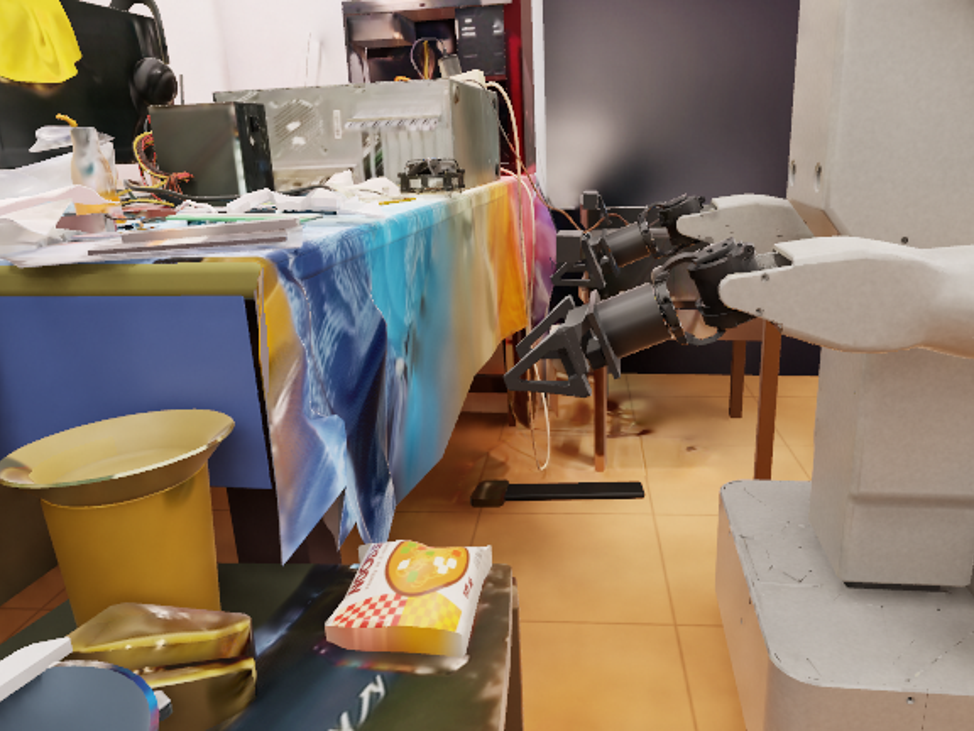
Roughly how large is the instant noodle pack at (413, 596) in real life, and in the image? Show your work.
Physical span ≈ 10.7 cm
Edge pixels: (346, 592), (478, 601)
Span in the image = √((478 - 346)² + (601 - 592)²) = 132 px
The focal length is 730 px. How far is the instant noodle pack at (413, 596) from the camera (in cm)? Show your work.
Depth = focal length × physical span / span in the image = 730 × 10.7 / 132 = 59.2 cm
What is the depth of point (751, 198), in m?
1.093
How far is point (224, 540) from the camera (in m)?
1.620
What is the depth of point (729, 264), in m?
0.634
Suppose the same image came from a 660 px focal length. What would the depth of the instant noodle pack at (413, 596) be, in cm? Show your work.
Depth = focal length × physical span / span in the image = 660 × 10.7 / 132 = 53.5 cm
